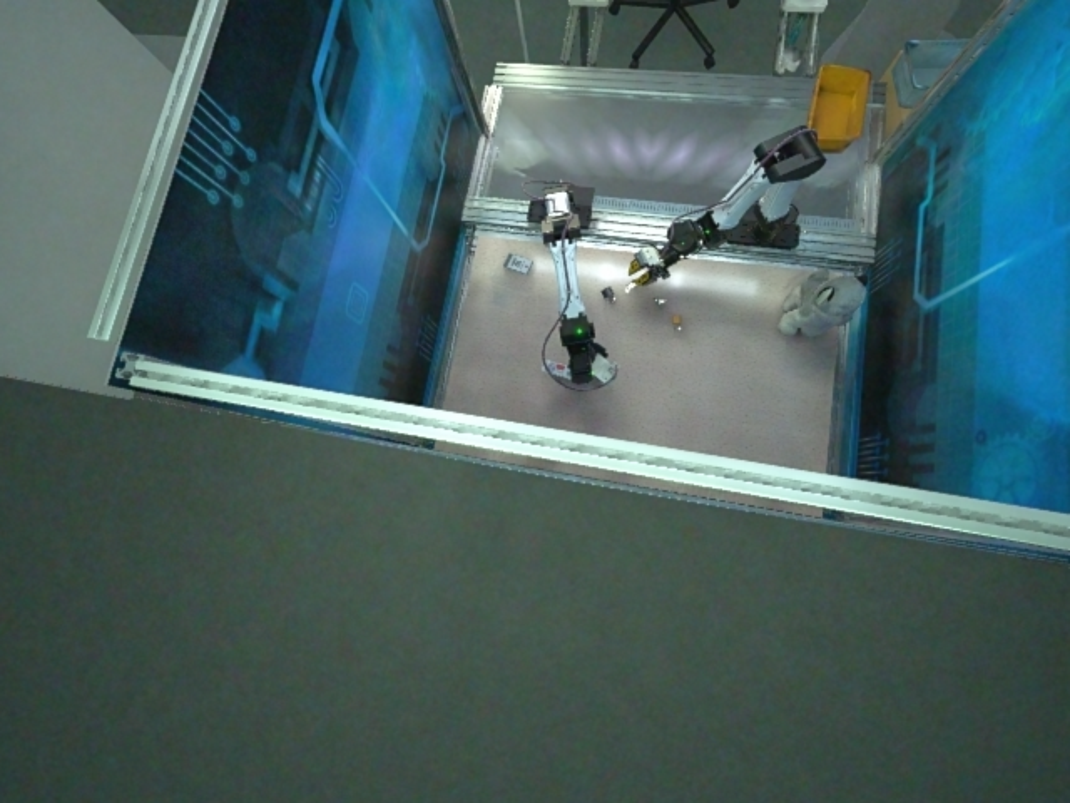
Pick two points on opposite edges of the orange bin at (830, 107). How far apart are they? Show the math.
Real size ≈ 15.3 cm
Edges: (810, 105), (864, 115)
Size in pixels = √((864 - 810)² + (115 - 105)²) = 55 px
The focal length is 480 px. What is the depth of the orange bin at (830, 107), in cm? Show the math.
Depth = focal length × real size / size in pixels = 480 × 15.3 / 55 = 133.5 cm
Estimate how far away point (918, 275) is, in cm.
115.2
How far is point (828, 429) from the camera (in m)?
1.316
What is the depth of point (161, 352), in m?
0.607
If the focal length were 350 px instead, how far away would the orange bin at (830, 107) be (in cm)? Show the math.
Depth = focal length × real size / size in pixels = 350 × 15.3 / 55 = 97.4 cm
